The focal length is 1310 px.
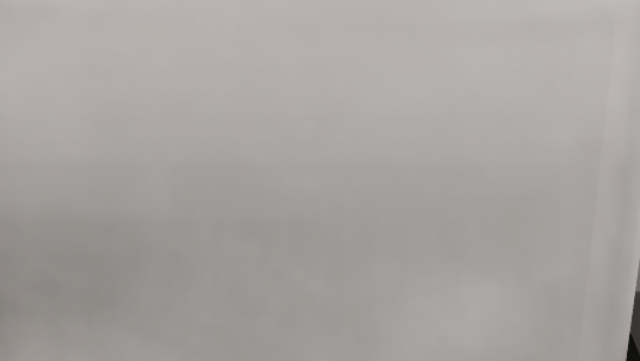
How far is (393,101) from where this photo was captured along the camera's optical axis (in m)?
0.098

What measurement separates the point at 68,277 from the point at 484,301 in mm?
33

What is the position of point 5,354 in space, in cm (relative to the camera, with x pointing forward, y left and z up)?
(10.8, 2.6, -1.4)

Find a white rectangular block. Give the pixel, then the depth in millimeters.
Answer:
[317,274], 105 millimeters

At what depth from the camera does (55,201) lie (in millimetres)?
101

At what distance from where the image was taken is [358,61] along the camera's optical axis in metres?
0.097

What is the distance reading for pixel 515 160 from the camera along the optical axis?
10.1 centimetres

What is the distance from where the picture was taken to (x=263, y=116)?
0.098 m

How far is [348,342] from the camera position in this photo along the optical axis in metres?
0.108

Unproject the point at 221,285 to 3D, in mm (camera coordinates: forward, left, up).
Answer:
(105, 8, -8)

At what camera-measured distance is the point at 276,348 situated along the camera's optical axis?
4.26 inches

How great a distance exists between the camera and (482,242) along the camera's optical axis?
0.104m
